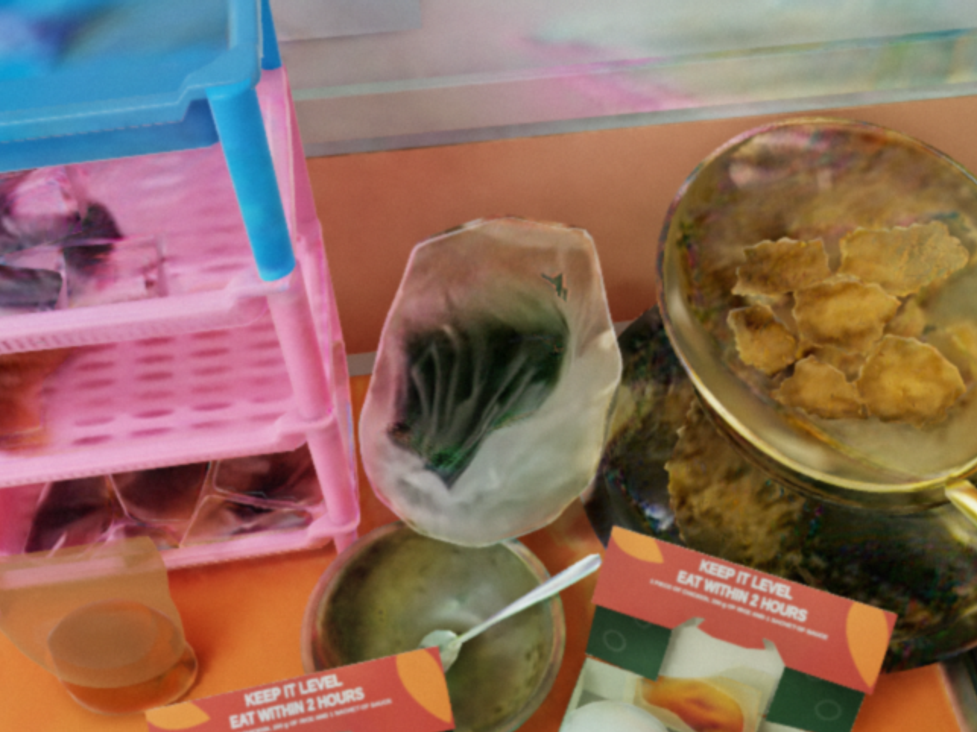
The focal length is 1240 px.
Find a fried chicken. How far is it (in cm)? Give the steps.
Location: (895, 392)
Edges: (867, 357), (947, 413)
Apparent span = √((947 - 867)² + (413 - 357)²) = 98 px
Physical span ≈ 7.1 cm
Depth = focal length × physical span / apparent span = 1240 × 7.1 / 98 = 89.8 cm
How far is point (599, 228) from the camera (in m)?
1.07
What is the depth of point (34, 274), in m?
0.73
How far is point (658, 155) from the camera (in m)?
1.01
